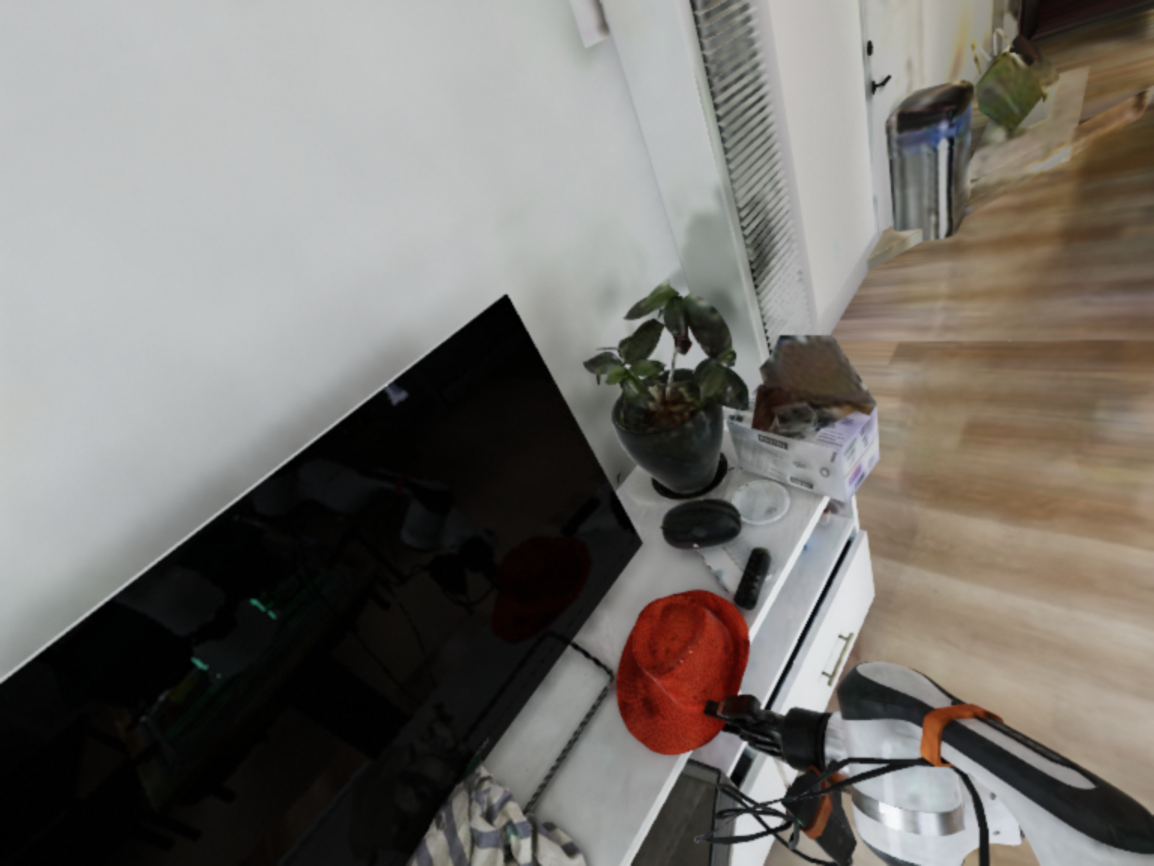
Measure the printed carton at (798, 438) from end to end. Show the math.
Real span ≈ 28.0 cm
Edge pixels: (769, 478), (853, 367)
Apparent span = sqrt((853 - 769)^2 + (478 - 367)^2) = 139 px
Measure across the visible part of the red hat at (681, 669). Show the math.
Real span ≈ 27.4 cm
Edge pixels: (654, 751), (707, 591)
Apparent span = sqrt((707 - 654)^2 + (751 - 591)^2) = 169 px
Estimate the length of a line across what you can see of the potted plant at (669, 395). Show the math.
Real span ≈ 30.2 cm
Edge pixels: (620, 444), (730, 335)
Apparent span = sqrt((730 - 620)^2 + (444 - 335)^2) = 155 px
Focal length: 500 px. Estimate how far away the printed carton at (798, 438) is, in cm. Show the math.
Distance from the camera = focal length * real span / apparent span = 500 * 28.0 / 139 = 100.7 cm
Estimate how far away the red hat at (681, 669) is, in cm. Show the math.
Distance from the camera = focal length * real span / apparent span = 500 * 27.4 / 169 = 81.1 cm
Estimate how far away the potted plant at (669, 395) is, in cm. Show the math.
Distance from the camera = focal length * real span / apparent span = 500 * 30.2 / 155 = 97.4 cm
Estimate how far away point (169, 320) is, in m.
0.666
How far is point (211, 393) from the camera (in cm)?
70.8
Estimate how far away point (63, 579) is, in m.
0.625
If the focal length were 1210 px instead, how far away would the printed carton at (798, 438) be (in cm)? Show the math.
Distance from the camera = focal length * real span / apparent span = 1210 * 28.0 / 139 = 243.7 cm
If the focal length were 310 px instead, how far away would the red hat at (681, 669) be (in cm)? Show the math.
Distance from the camera = focal length * real span / apparent span = 310 * 27.4 / 169 = 50.3 cm
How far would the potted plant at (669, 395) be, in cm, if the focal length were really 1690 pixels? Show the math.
Distance from the camera = focal length * real span / apparent span = 1690 * 30.2 / 155 = 329.3 cm
